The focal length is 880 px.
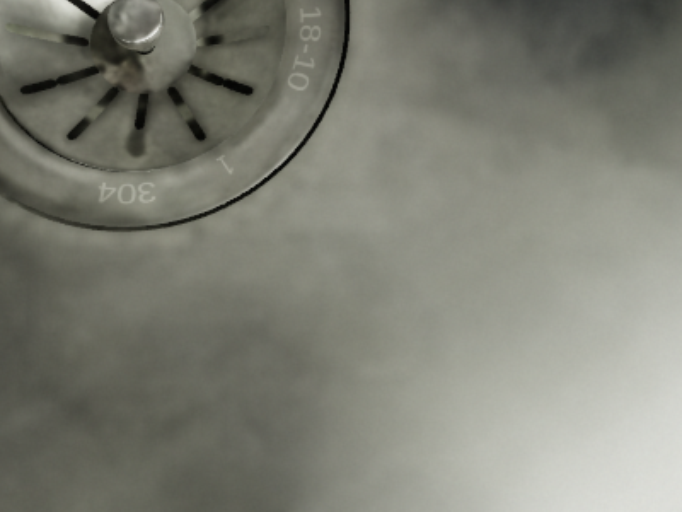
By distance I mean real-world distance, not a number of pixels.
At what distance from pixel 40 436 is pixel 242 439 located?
0.163 ft

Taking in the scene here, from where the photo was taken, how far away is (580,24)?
9.42 inches

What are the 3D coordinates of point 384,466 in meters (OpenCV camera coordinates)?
(0.010, 0.051, 0.217)

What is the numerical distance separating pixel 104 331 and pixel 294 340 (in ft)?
0.156

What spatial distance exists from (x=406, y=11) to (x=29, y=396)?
139 mm

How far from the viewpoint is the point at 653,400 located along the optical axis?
223 millimetres

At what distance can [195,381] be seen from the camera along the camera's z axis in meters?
0.217

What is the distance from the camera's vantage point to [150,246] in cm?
22.2

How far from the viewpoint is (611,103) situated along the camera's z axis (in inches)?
9.28

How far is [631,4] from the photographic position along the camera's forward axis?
0.241m

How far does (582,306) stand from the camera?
0.742 feet

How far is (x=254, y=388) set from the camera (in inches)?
8.58

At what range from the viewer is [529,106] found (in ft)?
0.768

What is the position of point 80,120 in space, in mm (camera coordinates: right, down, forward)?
(-72, -37, 240)

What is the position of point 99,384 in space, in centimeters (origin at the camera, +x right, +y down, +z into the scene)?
(-6.0, 3.2, 21.5)
